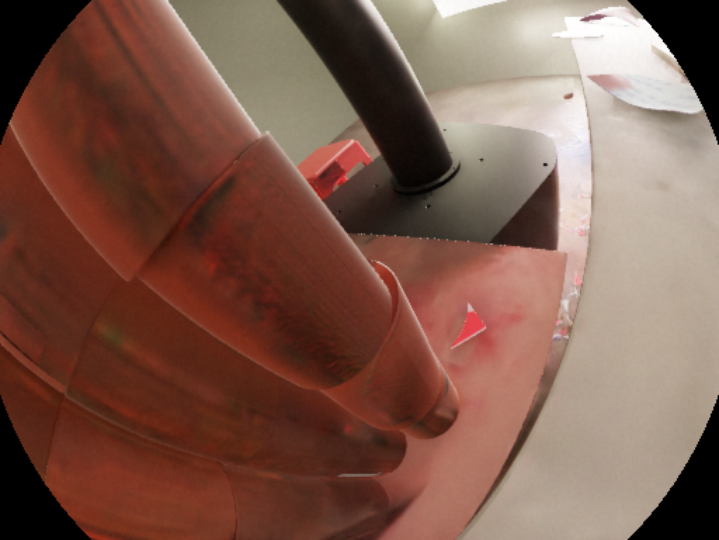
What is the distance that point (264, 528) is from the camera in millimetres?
92

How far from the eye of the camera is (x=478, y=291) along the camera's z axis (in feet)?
1.077

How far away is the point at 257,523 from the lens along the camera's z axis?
0.296 feet

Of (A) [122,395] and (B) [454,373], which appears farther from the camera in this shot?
(B) [454,373]

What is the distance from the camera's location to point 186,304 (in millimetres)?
74

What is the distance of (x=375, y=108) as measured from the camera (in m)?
0.457

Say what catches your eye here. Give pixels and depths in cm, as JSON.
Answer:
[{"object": "reddish-brown cylinder", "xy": [270, 279], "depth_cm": 7.8}]

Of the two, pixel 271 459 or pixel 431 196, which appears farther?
pixel 431 196

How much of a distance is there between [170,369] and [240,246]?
0.208ft

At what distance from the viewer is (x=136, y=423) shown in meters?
0.068

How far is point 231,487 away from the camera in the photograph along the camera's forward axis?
100mm

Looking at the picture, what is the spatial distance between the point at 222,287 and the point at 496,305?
0.317 m

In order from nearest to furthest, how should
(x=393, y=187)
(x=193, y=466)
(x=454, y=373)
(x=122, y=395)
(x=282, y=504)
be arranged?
(x=122, y=395), (x=193, y=466), (x=282, y=504), (x=454, y=373), (x=393, y=187)

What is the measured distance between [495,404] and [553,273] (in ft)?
0.600

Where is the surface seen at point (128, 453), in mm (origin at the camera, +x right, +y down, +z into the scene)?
(-106, 84, 65)

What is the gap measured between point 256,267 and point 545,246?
0.659m

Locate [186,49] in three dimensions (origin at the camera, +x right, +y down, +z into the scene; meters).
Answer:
(-0.053, -0.067, 0.047)

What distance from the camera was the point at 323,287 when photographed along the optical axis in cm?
9.2
